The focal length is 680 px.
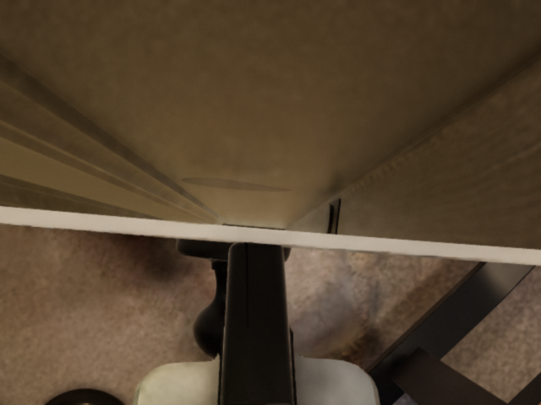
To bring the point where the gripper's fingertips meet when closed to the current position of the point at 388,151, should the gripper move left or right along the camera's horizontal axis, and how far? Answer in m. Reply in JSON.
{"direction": "right", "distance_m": 0.042}

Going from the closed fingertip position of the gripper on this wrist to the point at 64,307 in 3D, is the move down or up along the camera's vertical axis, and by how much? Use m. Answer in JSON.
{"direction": "down", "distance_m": 0.185}

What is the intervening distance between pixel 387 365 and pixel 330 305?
0.171 meters

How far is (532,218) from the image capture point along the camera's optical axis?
10.6 centimetres

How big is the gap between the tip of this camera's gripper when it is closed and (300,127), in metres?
0.078

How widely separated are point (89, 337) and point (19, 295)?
0.515 feet

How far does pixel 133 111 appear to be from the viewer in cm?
19.2

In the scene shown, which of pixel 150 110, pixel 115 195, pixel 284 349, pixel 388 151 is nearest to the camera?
pixel 284 349

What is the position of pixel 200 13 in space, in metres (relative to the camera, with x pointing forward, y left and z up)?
(0.105, 0.011, 0.029)

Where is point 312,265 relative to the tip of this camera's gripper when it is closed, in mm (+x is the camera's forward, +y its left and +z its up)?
(1163, -82, -105)

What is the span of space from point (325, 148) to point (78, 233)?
112.7cm

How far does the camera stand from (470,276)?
1.184m

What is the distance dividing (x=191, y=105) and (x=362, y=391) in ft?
0.329

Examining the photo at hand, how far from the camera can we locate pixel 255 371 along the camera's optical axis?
97 mm

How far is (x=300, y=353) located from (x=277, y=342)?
1210 millimetres

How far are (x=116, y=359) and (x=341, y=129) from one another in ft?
3.836

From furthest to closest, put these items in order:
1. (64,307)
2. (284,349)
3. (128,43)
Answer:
(64,307)
(128,43)
(284,349)

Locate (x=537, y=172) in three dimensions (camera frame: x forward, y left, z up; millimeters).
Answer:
(106, -41, 5)

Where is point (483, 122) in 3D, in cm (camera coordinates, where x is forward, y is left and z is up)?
(13.7, -4.2, 1.6)

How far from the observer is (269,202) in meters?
0.540

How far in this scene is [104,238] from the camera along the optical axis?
1291mm

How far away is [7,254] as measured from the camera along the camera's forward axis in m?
1.286

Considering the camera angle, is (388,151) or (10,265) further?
(10,265)

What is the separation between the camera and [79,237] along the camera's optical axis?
4.233 ft

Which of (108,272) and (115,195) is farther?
(108,272)

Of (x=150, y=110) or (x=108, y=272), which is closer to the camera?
(x=150, y=110)

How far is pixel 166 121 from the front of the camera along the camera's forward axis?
0.205m
